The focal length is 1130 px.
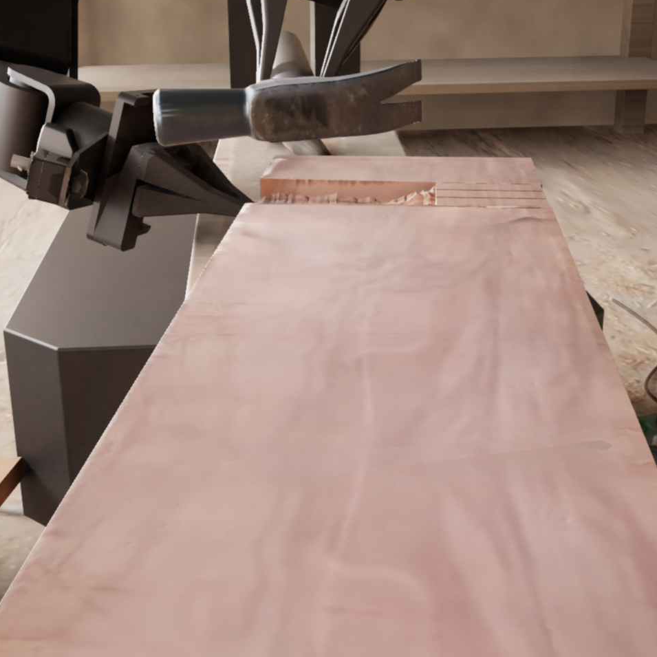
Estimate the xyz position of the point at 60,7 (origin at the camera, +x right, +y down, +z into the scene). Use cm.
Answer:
(-20.6, -24.8, 86.9)

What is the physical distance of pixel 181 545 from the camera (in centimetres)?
30.6

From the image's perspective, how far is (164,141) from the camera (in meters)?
0.503

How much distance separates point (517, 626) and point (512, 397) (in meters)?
0.135

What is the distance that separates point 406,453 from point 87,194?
43.4 cm

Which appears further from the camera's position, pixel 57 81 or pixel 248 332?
pixel 57 81

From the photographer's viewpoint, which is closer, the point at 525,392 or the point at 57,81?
the point at 525,392

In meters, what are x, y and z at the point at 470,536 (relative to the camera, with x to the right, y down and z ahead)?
(0.039, 0.057, 0.309)

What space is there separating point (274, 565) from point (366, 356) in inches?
5.84

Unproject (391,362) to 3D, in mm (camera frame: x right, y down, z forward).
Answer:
(24, 13, 427)

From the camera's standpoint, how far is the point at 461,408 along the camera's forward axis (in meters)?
0.387

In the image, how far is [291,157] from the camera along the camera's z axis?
31.00 inches

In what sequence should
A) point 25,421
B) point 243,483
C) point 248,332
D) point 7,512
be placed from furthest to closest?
point 7,512 → point 25,421 → point 248,332 → point 243,483

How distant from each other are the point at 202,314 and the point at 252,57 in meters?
0.814

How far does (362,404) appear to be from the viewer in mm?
391

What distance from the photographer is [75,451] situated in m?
1.097

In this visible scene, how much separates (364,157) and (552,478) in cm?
47.5

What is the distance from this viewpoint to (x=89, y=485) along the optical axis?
1.107ft

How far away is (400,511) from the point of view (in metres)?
0.322

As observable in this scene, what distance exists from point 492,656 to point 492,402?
14.2 cm

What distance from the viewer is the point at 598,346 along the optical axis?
441 millimetres

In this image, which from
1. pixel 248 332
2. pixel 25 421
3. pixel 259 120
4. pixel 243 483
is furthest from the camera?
pixel 25 421

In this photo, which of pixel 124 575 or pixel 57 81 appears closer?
pixel 124 575
